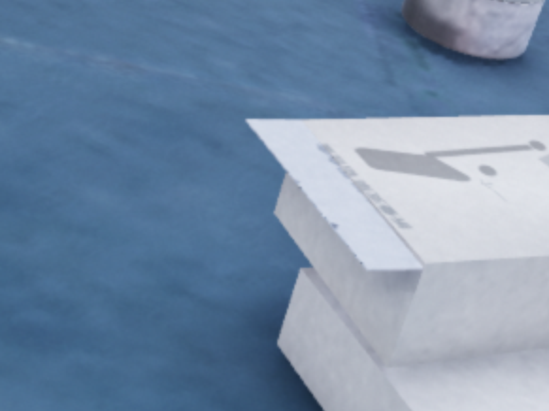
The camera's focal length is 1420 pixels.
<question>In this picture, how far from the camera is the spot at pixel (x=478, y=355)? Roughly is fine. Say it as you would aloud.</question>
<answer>thirty-four centimetres</answer>
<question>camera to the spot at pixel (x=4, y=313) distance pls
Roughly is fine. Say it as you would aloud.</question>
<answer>thirty-five centimetres</answer>
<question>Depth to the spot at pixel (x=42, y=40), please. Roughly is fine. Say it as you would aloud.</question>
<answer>forty-nine centimetres</answer>
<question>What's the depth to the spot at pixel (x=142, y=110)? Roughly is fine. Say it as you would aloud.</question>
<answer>forty-seven centimetres</answer>
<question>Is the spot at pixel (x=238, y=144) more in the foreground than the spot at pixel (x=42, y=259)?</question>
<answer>no</answer>
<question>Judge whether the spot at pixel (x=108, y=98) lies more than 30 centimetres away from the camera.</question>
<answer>yes</answer>
